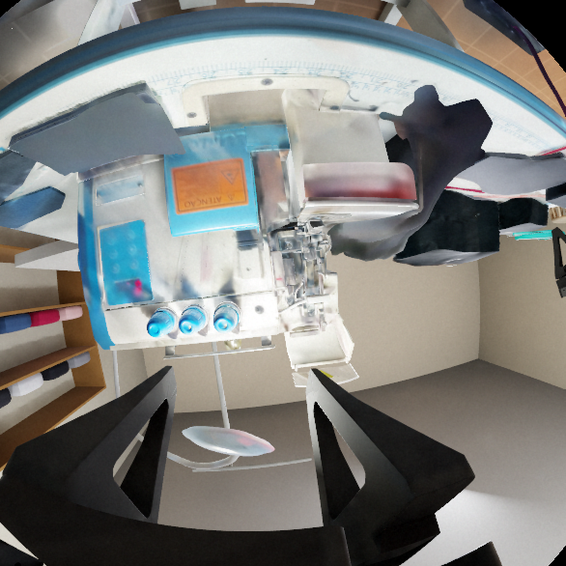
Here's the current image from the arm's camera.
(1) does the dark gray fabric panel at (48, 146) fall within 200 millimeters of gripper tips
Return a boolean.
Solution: false
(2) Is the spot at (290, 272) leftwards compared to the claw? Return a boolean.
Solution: false
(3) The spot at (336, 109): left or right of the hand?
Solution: right
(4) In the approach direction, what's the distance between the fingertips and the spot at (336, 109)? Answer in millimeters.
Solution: about 156 millimeters
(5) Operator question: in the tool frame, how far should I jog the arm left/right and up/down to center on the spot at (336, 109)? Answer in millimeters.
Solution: right 82 millimeters, up 151 millimeters
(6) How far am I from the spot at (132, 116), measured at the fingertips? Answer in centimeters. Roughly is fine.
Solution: about 19 centimeters
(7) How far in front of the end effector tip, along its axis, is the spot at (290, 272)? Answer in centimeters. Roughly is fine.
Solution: about 15 centimeters
